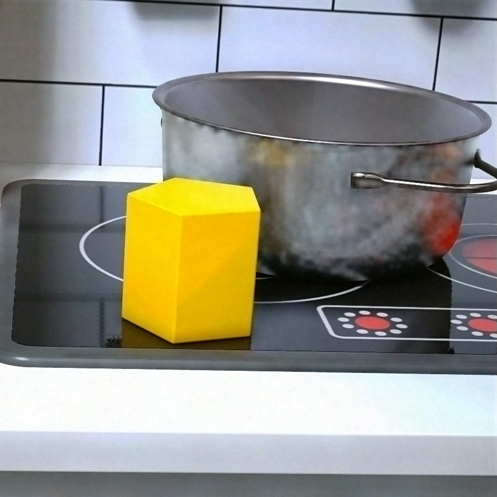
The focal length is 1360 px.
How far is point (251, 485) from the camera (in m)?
0.37
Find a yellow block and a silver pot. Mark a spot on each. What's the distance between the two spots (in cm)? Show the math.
Yellow block: at (214, 241), depth ≈ 39.4 cm
Silver pot: at (365, 192), depth ≈ 44.2 cm
Gap in the image plane ≈ 5.3 cm
Depth gap = 44.2 - 39.4 = 4.8 cm
Distance = √(gap in the image plane² + depth gap²) = √(5.3² + 4.8²) = 7.2 cm
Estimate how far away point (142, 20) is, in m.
0.59
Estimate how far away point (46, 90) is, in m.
0.59
